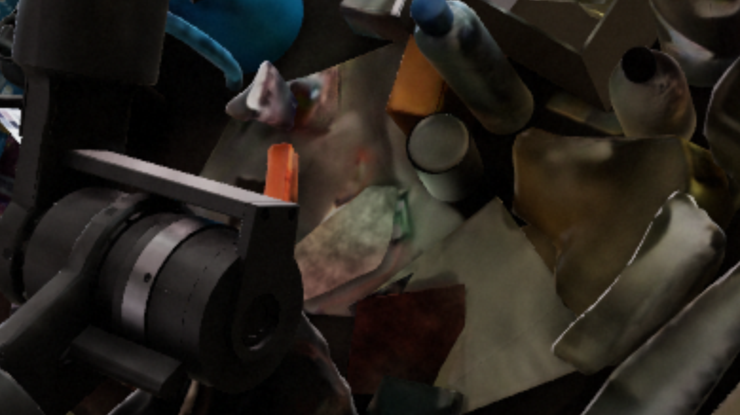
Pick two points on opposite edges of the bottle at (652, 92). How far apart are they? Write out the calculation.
True size ~ 6.3 cm
Opposite edges: (609, 92), (690, 92)
Size in pixels = 690 - 609 = 81 px
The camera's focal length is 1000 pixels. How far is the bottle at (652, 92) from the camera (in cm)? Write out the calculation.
Depth = focal length * true size / size in pixels = 1000 * 6.3 / 81 = 77.8 cm
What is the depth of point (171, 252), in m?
0.411
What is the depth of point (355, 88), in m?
0.972
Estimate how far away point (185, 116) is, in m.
1.035
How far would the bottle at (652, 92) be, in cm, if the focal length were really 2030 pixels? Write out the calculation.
Depth = focal length * true size / size in pixels = 2030 * 6.3 / 81 = 157.9 cm
